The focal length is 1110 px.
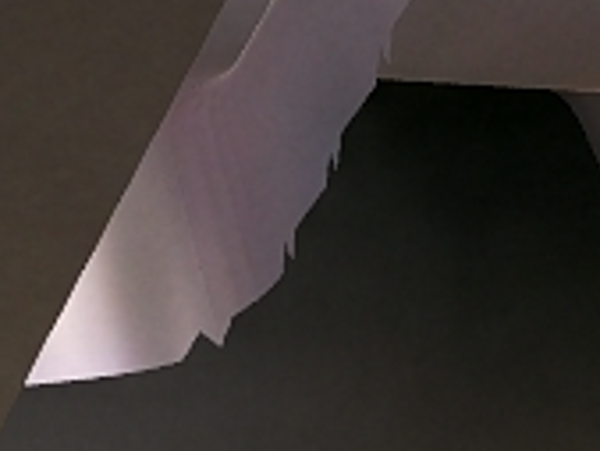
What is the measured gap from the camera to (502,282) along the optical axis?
29.13 inches

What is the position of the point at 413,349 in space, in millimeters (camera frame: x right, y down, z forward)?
(70, 76, 683)

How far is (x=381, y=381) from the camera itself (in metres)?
0.662

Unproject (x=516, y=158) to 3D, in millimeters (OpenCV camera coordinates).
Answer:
(160, -49, 812)

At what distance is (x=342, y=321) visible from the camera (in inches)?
26.56

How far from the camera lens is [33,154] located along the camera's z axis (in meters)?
0.187

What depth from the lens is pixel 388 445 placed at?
641 mm

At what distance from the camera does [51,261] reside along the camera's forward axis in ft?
0.712

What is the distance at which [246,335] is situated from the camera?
25.41 inches

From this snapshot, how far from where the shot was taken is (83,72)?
0.564 feet

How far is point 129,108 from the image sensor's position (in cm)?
18.1
